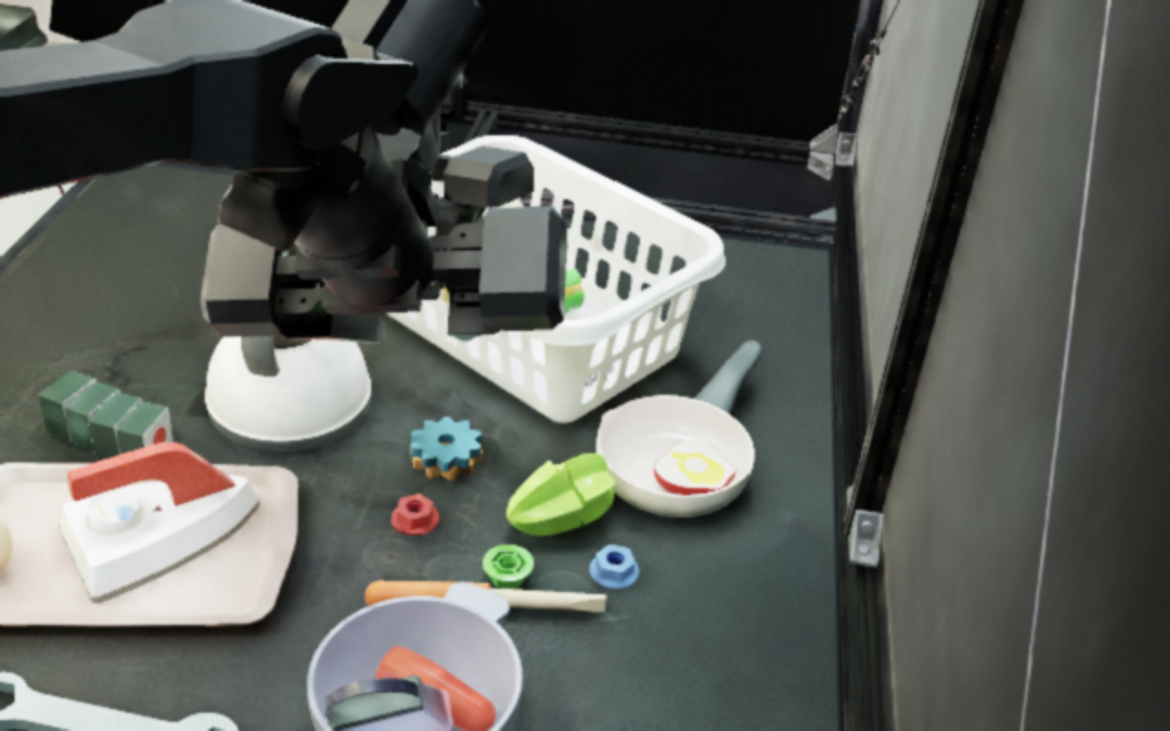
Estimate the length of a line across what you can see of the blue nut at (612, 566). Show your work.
Actual size ≈ 3.3 cm
Opposite edges: (590, 566), (638, 566)
Apparent size = 638 − 590 = 48 px
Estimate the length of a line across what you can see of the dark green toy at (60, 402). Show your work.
Actual size ≈ 5.0 cm
Opposite edges: (47, 433), (74, 371)
Apparent size = √((74 − 47)² + (433 − 371)²) = 68 px
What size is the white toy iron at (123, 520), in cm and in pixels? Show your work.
Actual size ≈ 11.3 cm
Opposite edges: (65, 545), (229, 475)
Apparent size = √((229 − 65)² + (545 − 475)²) = 178 px
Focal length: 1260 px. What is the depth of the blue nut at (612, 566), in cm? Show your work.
Depth = focal length × actual size ÷ apparent size = 1260 × 3.3 ÷ 48 = 86.6 cm
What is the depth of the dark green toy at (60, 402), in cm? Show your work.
Depth = focal length × actual size ÷ apparent size = 1260 × 5.0 ÷ 68 = 92.6 cm
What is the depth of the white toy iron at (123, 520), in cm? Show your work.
Depth = focal length × actual size ÷ apparent size = 1260 × 11.3 ÷ 178 = 80.0 cm
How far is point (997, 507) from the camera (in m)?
0.571
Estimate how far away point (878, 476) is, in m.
0.850
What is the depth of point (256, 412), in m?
0.920
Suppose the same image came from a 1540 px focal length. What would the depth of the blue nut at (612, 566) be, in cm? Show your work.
Depth = focal length × actual size ÷ apparent size = 1540 × 3.3 ÷ 48 = 105.9 cm
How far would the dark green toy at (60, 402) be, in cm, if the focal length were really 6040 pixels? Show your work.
Depth = focal length × actual size ÷ apparent size = 6040 × 5.0 ÷ 68 = 444.1 cm
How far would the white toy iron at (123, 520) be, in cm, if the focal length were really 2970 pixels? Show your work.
Depth = focal length × actual size ÷ apparent size = 2970 × 11.3 ÷ 178 = 188.5 cm
